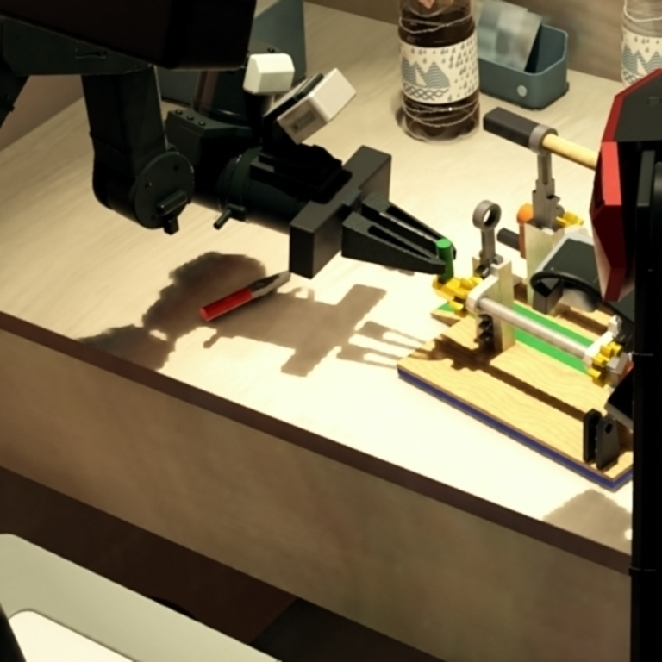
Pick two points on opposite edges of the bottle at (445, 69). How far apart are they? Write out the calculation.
Real span ≈ 6.4 cm
Opposite edges: (400, 72), (478, 68)
Span in the image = √((478 − 400)² + (72 − 68)²) = 78 px
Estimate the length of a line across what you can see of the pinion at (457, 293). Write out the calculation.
Real span ≈ 2.7 cm
Opposite edges: (457, 277), (458, 316)
Span in the image = √((458 − 457)² + (316 − 277)²) = 39 px
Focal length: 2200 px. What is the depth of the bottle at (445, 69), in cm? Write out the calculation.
Depth = focal length × real span / span in the image = 2200 × 6.4 / 78 = 180.5 cm
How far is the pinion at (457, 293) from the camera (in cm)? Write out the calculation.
Depth = focal length × real span / span in the image = 2200 × 2.7 / 39 = 152.3 cm
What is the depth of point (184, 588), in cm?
230.8
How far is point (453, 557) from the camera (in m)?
1.507
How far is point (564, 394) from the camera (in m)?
1.513
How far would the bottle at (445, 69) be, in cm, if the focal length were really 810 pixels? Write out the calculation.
Depth = focal length × real span / span in the image = 810 × 6.4 / 78 = 66.5 cm
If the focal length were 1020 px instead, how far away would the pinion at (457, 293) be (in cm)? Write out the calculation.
Depth = focal length × real span / span in the image = 1020 × 2.7 / 39 = 70.6 cm
